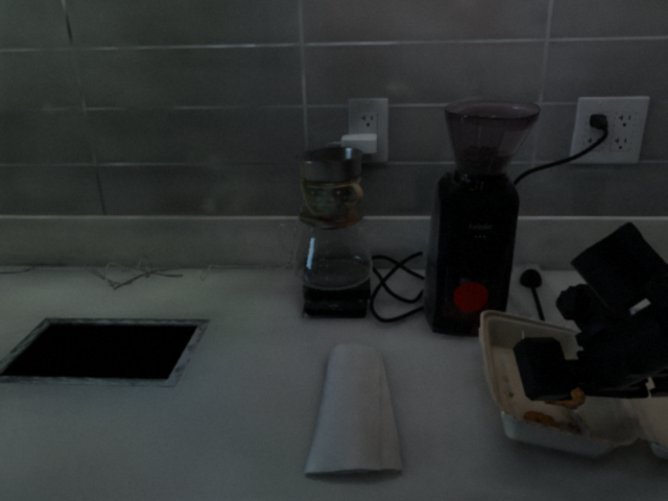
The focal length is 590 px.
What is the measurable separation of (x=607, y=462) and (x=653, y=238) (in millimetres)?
560

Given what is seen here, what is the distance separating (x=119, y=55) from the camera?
3.358 feet

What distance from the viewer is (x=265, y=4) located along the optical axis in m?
0.974

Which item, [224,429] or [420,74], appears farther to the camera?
[420,74]

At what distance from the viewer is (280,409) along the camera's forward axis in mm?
760

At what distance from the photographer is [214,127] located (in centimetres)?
106.4

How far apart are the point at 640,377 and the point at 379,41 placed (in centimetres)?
66.7

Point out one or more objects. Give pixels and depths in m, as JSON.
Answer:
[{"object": "black coffee grinder", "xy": [469, 205], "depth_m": 0.844}, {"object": "coffee dripper", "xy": [334, 163], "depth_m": 0.912}, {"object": "white folded paper towel", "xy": [351, 384], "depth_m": 0.768}, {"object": "black kitchen scale", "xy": [357, 303], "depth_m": 0.980}, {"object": "glass coffee carafe", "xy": [335, 264], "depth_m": 0.971}]

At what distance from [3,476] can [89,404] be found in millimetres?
135

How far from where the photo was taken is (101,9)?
0.995m

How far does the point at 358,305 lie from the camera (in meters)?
0.976

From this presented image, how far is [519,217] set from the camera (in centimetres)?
108.5

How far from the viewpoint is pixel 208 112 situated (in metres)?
1.053

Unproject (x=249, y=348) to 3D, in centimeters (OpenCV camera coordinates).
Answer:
(-12.8, 14.8, 89.4)

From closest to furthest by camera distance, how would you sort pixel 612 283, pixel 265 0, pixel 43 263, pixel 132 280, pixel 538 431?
pixel 612 283, pixel 538 431, pixel 265 0, pixel 132 280, pixel 43 263

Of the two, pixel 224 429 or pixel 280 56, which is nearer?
pixel 224 429

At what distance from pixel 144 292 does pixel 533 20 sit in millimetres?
814

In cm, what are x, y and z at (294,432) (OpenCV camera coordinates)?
(-4.8, 22.3, 72.0)
